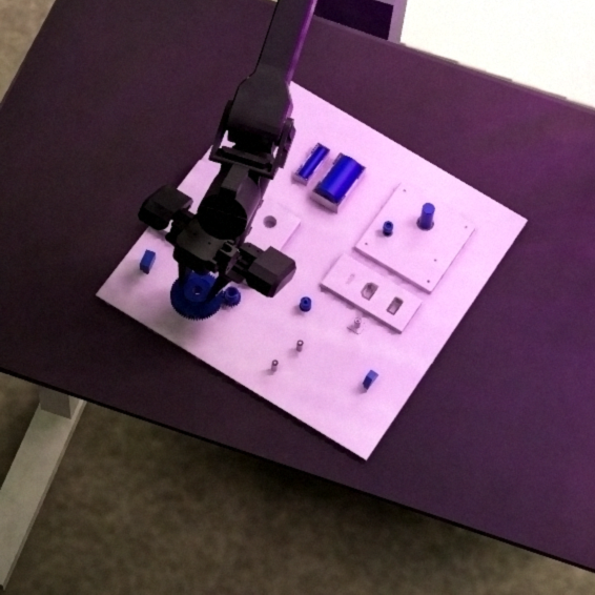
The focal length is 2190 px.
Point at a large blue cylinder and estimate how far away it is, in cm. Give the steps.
Pixel: (342, 185)
Endpoints: (326, 197), (354, 159)
Size in the image = sqrt((354 - 326)**2 + (197 - 159)**2) = 47 px
Physical size ~ 6.0 cm
Depth = focal length * physical size / size in the image = 2190 * 6.0 / 47 = 279.6 cm
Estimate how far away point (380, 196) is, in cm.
274.3
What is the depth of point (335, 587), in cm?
338.5
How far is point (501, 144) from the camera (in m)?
2.811
